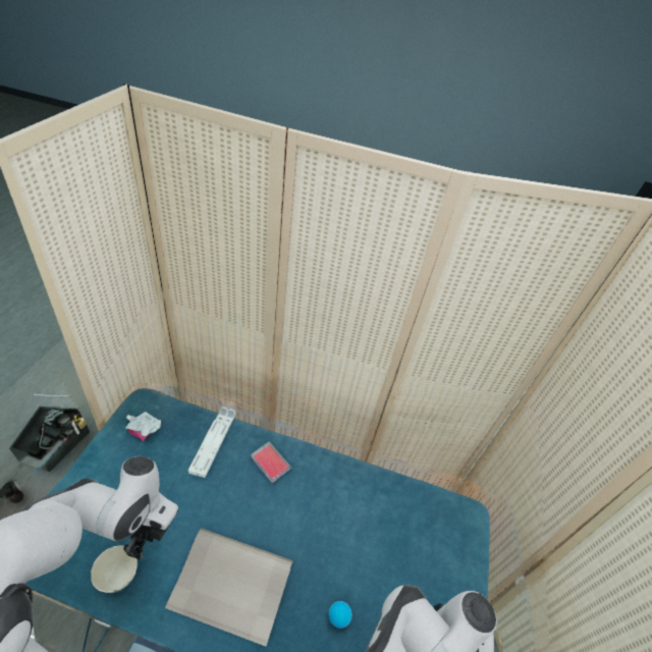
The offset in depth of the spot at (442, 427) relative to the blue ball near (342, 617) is 0.71 metres.
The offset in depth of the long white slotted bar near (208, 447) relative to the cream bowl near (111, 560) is 0.29 metres.
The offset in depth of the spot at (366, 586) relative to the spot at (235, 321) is -0.44 metres.
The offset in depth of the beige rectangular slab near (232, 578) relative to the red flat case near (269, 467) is -0.27 metres.
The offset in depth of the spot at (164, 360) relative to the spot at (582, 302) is 0.60 metres.
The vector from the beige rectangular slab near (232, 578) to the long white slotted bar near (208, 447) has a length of 0.44 metres.
